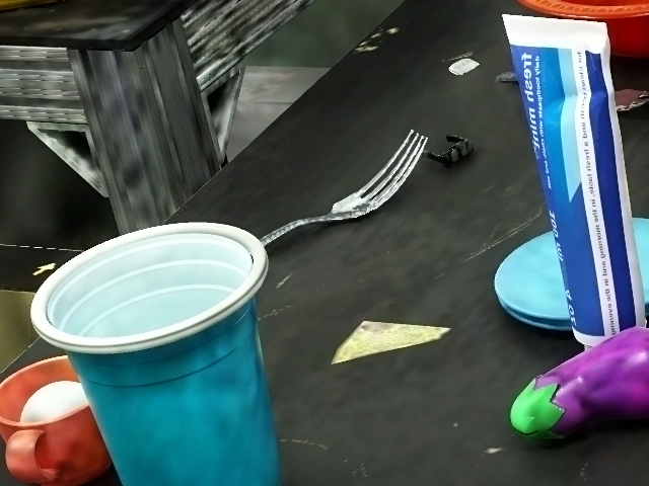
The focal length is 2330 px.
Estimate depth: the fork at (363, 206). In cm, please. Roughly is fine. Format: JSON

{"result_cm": 126}

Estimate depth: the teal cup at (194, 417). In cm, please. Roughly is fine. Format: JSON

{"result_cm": 96}

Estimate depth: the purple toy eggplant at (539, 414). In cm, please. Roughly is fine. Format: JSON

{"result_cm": 100}

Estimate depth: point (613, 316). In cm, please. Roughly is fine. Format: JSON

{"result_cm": 103}

